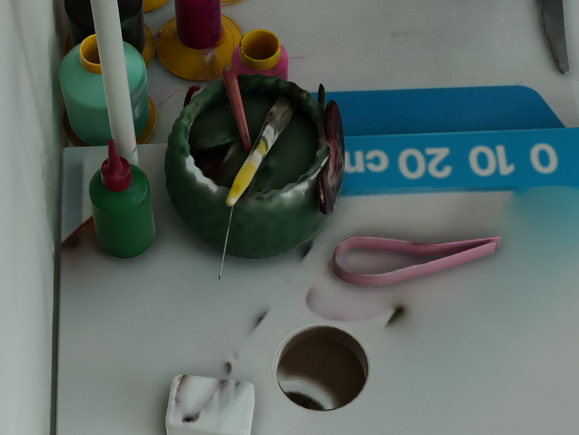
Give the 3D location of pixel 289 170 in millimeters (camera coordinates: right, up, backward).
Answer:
(0, 33, -1042)

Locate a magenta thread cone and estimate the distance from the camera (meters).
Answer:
(204, 38), 1.161 meters

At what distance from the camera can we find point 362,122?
116.4 centimetres

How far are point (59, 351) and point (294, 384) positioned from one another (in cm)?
16.6

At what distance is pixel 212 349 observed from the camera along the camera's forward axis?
103.8cm

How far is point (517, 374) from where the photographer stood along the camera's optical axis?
3.386 ft

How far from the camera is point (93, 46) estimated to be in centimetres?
109.8

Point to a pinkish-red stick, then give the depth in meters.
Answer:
[242, 125], 1.043 meters

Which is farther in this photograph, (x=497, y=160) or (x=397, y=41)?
(x=397, y=41)

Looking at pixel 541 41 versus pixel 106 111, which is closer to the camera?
pixel 106 111

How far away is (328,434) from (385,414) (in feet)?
0.136

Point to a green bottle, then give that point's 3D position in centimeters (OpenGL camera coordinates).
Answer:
[120,235], at (-11.8, -1.2, -103.9)

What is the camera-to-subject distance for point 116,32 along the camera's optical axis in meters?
0.903

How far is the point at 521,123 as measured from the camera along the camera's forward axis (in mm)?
1166

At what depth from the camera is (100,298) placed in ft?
3.468

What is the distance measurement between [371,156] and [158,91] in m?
0.182

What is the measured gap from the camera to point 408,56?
119.7 centimetres

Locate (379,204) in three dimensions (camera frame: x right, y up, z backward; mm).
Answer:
(67, 10, -1100)

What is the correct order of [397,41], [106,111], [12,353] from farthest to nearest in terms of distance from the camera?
[397,41], [106,111], [12,353]

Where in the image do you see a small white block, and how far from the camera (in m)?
[190, 416], 0.986 m

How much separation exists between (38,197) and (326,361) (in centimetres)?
23.4

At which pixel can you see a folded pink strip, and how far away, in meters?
(485, 248), 1.069 meters
